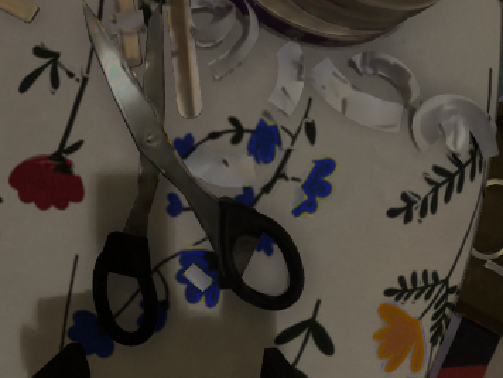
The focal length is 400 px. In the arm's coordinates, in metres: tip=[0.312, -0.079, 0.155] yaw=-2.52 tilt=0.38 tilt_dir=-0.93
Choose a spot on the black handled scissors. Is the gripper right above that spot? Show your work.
Black handled scissors: pixel (147, 113)
Going straight down, the gripper lands at: (185, 287)
Error right in the picture ≈ -0.014 m
Error up in the picture ≈ 0.067 m
Picture right, in the arm's axes = (cos(yaw), sin(yaw)) = (cos(-2.52), sin(-2.52)) = (-0.813, -0.582)
Picture up, in the arm's axes = (-sin(yaw), cos(yaw)) = (0.582, -0.813)
Move = error right × picture right + error up × picture up = -0.014 × (-0.813, -0.582) + 0.067 × (0.582, -0.813) = (0.050, -0.046) m
New position = tip + move = (0.312, -0.079) + (0.050, -0.046) = (0.362, -0.125) m
Distance to move = √(0.050² + (-0.046)²) = 0.068 m
Lined up (within 0.02 m)? 0.068 ≥ 0.02, so no
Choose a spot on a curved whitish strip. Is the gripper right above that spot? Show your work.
Curved whitish strip: pixel (284, 95)
Going straight down, the gripper lands at: (185, 287)
Error right in the picture ≈ 0.037 m
Error up in the picture ≈ 0.073 m
Picture right, in the arm's axes = (cos(yaw), sin(yaw)) = (cos(-2.52), sin(-2.52)) = (-0.813, -0.582)
Picture up, in the arm's axes = (-sin(yaw), cos(yaw)) = (0.582, -0.813)
Move = error right × picture right + error up × picture up = 0.037 × (-0.813, -0.582) + 0.073 × (0.582, -0.813) = (0.012, -0.081) m
New position = tip + move = (0.312, -0.079) + (0.012, -0.081) = (0.324, -0.160) m
Distance to move = √(0.012² + (-0.081)²) = 0.082 m
Lined up (within 0.02 m)? 0.082 ≥ 0.02, so no
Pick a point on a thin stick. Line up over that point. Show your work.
Thin stick: pixel (180, 48)
Going straight down, the gripper lands at: (185, 287)
Error right in the picture ≈ -0.001 m
Error up in the picture ≈ 0.091 m
Picture right, in the arm's axes = (cos(yaw), sin(yaw)) = (cos(-2.52), sin(-2.52)) = (-0.813, -0.582)
Picture up, in the arm's axes = (-sin(yaw), cos(yaw)) = (0.582, -0.813)
Move = error right × picture right + error up × picture up = -0.001 × (-0.813, -0.582) + 0.091 × (0.582, -0.813) = (0.054, -0.073) m
New position = tip + move = (0.312, -0.079) + (0.054, -0.073) = (0.366, -0.152) m
Distance to move = √(0.054² + (-0.073)²) = 0.091 m
Lined up before moving (within 0.02 m)? 0.091 ≥ 0.02, so no
